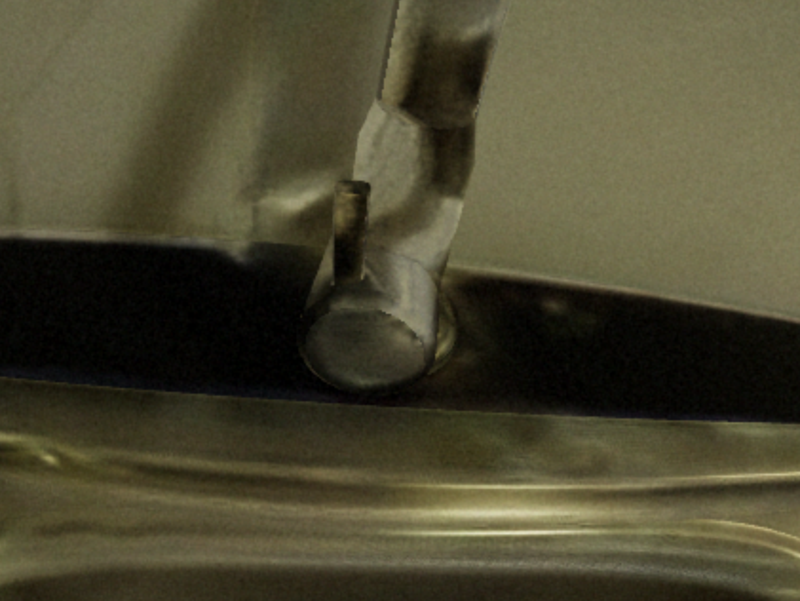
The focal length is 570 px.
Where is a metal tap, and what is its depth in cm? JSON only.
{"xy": [344, 333], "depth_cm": 14.2}
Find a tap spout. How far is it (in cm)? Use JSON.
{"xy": [453, 67], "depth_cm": 12.2}
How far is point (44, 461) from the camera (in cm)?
14.3
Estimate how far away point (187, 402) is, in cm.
16.8
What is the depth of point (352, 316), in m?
0.138
